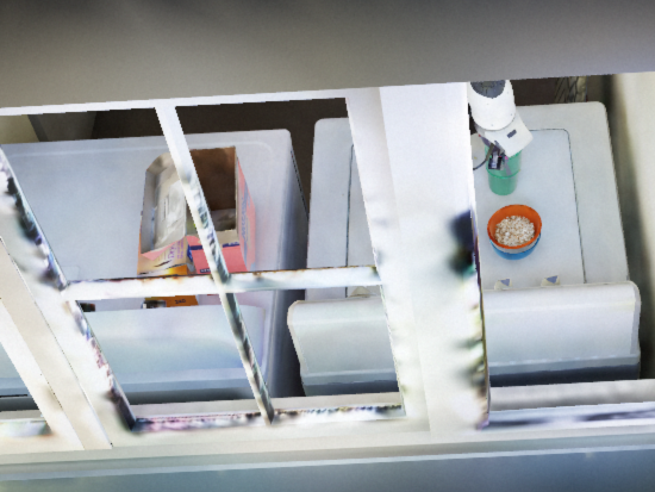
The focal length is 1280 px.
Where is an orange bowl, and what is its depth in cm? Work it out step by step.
Position in the image: (494, 219)
Endpoints: (487, 226), (541, 226)
Size in pixels = 541 - 487 = 54 px
Real size ≈ 11.5 cm
Depth = focal length * real size / size in pixels = 1280 * 11.5 / 54 = 272.6 cm
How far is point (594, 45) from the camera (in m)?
1.553
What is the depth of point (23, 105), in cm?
160.5
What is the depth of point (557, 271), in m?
2.712
